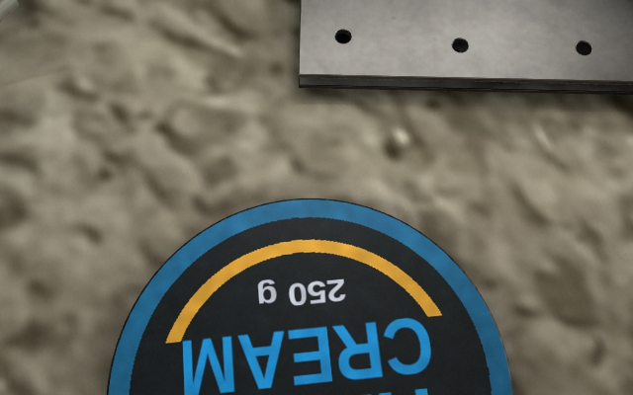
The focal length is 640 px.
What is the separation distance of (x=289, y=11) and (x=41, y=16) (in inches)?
2.82

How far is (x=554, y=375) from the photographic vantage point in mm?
155

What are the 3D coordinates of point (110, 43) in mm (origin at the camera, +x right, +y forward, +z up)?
(-59, 183, 44)

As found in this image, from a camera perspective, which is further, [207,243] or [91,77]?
[91,77]

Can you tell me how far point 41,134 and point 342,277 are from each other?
3.62 inches

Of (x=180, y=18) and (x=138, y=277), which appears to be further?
(x=180, y=18)

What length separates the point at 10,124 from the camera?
17.4cm

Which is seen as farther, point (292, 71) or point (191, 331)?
point (292, 71)

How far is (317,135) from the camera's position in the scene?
0.175 meters

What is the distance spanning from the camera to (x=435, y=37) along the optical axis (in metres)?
0.176

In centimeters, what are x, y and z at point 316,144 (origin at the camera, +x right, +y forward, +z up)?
(0.0, 17.4, 1.4)

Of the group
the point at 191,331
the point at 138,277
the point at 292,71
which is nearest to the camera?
the point at 191,331

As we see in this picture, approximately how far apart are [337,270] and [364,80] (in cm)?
5.9

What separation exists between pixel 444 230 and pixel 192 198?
6.6 centimetres

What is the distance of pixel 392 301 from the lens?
143 millimetres

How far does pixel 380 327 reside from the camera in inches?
5.57

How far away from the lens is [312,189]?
170 mm

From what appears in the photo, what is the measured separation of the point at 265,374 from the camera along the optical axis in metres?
0.138

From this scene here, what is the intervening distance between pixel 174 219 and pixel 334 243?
0.045 metres

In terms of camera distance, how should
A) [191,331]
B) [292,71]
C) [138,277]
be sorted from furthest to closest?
[292,71] → [138,277] → [191,331]

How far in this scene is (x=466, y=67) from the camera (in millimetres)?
173

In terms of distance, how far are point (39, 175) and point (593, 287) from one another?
146 millimetres

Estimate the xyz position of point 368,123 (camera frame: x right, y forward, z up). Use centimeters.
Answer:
(1.4, 17.6, 2.0)
